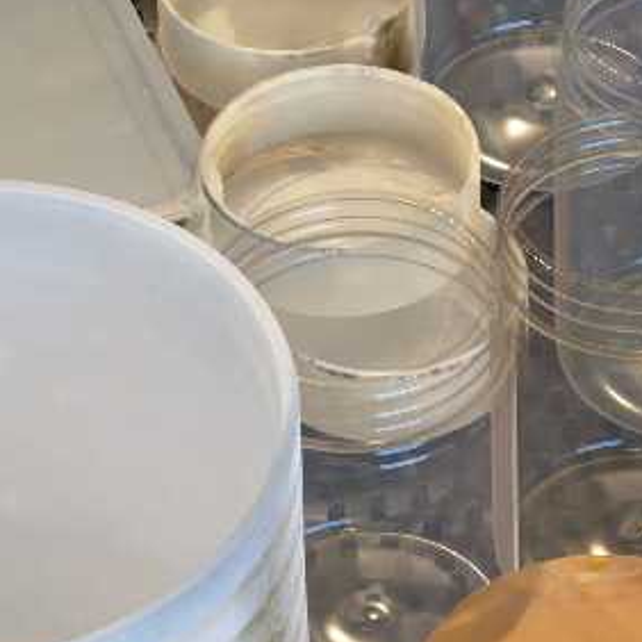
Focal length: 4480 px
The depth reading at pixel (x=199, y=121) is 1021 mm.
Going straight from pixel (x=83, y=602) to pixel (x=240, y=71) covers 212 mm.
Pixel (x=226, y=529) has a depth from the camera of 779 mm.
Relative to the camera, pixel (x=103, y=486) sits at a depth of 803 mm.
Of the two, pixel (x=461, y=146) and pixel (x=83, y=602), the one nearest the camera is pixel (x=83, y=602).
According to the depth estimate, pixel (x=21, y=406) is 797 mm from the camera.
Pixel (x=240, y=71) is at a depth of 1005 mm.
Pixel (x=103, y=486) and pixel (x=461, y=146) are 208 mm apart.
